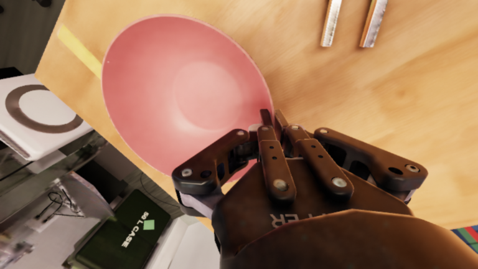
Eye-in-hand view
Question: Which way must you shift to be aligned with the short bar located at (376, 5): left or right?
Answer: right

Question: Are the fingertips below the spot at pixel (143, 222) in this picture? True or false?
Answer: false

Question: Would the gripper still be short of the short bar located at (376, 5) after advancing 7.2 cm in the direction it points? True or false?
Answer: false

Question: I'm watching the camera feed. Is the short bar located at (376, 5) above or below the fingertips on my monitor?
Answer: above

